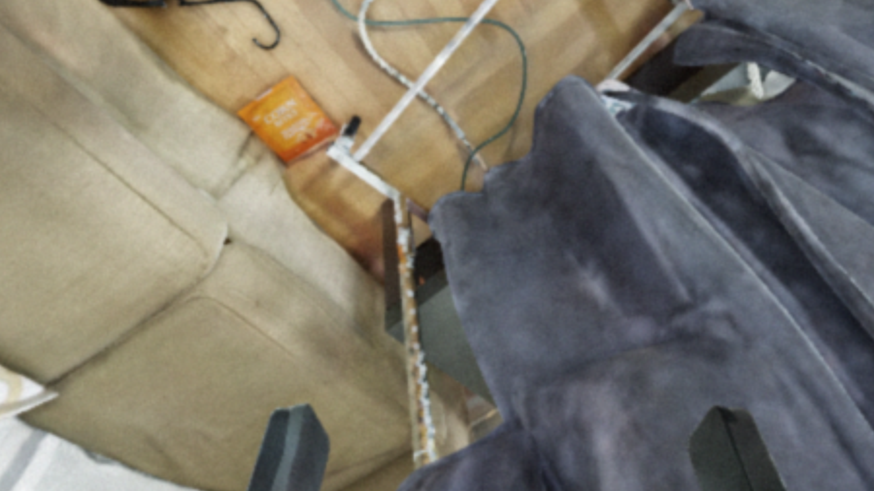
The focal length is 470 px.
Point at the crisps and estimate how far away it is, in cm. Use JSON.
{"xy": [278, 125], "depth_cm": 100.3}
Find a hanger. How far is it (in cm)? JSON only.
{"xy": [121, 0], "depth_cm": 85.5}
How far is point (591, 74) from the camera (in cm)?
110.0
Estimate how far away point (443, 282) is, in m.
0.794
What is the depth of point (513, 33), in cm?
101.0
